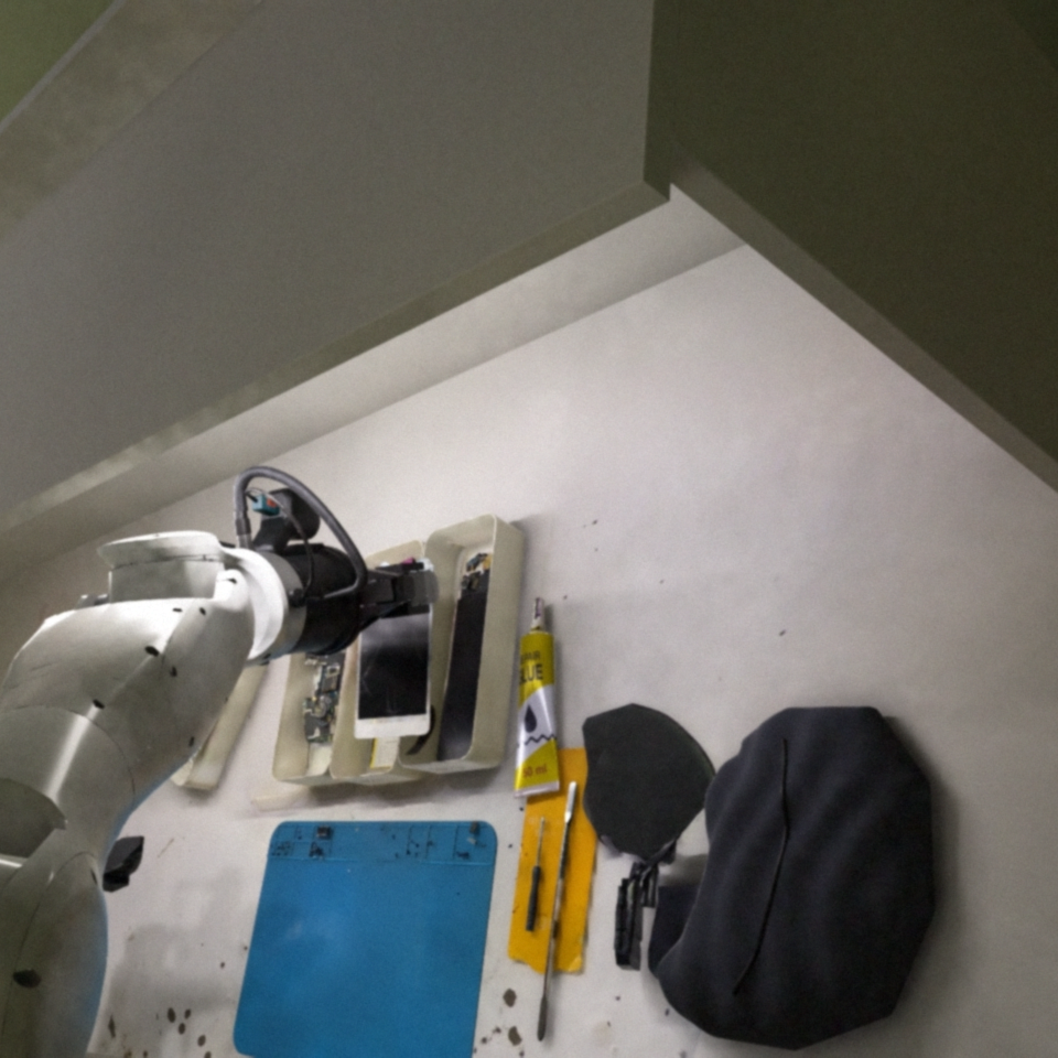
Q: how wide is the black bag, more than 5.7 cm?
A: Yes
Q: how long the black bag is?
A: 20.7 cm
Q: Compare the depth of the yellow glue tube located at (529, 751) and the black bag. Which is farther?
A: The yellow glue tube
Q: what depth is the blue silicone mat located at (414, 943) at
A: 98.1 cm
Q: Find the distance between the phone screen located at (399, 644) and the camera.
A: 99.4 cm
